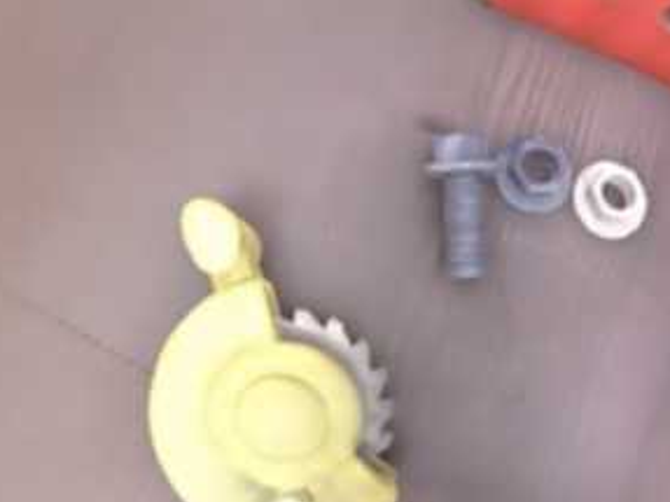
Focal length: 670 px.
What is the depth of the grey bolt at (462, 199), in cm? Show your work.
Actual size ≈ 5.2 cm
Edge pixels: (462, 133), (462, 277)
Size in the image = 277 - 133 = 144 px
Distance = focal length · actual size / size in the image = 670 · 5.2 / 144 = 24.2 cm
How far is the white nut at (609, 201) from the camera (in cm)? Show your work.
Actual size ≈ 3.1 cm
Edge pixels: (609, 161), (609, 238)
Size in the image = 238 - 161 = 77 px
Distance = focal length · actual size / size in the image = 670 · 3.1 / 77 = 27.0 cm
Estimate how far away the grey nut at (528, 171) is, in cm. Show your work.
Actual size ≈ 3.2 cm
Edge pixels: (504, 147), (559, 202)
Size in the image = √((559 - 504)² + (202 - 147)²) = 78 px
Distance = focal length · actual size / size in the image = 670 · 3.2 / 78 = 27.5 cm
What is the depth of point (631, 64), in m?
0.27
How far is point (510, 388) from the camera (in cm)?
24.6
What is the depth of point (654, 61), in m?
0.26
